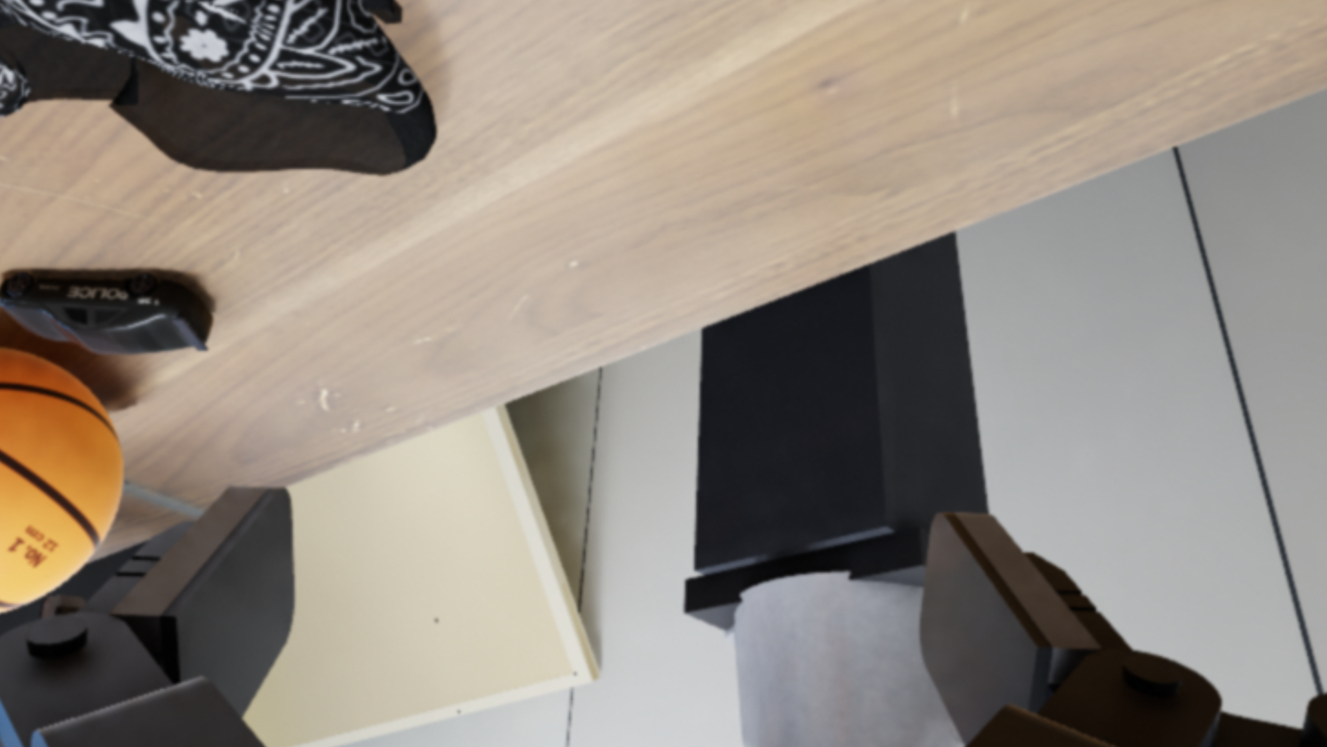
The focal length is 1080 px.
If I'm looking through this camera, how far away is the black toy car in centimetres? 42.6
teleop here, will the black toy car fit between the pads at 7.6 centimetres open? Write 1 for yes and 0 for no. 1
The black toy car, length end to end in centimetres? 8.2
